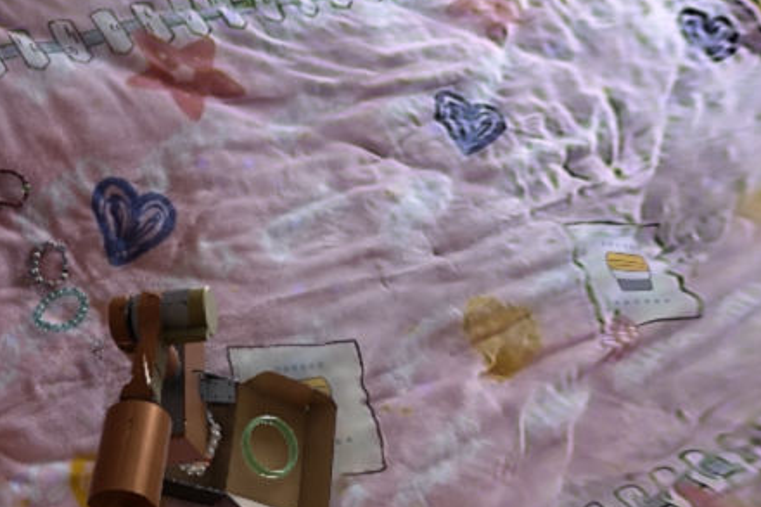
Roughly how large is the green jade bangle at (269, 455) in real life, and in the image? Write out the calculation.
Actual size ≈ 7.6 cm
Edge pixels: (269, 417), (269, 477)
Size in pixels = 477 − 417 = 60 px
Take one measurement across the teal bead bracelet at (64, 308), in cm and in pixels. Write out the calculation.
Actual size ≈ 7.6 cm
Edge pixels: (34, 324), (86, 298)
Size in pixels = √((86 − 34)² + (324 − 298)²) = 58 px
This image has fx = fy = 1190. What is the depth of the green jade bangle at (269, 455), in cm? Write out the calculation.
Depth = focal length × actual size / size in pixels = 1190 × 7.6 / 60 = 150.7 cm
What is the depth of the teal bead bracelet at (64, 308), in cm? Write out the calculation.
Depth = focal length × actual size / size in pixels = 1190 × 7.6 / 58 = 155.9 cm
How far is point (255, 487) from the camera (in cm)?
141.2
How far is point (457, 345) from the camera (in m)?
1.629
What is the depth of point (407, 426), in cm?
153.2
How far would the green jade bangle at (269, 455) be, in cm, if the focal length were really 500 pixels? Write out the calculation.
Depth = focal length × actual size / size in pixels = 500 × 7.6 / 60 = 63.3 cm
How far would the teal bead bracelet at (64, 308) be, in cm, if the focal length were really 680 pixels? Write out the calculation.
Depth = focal length × actual size / size in pixels = 680 × 7.6 / 58 = 89.1 cm
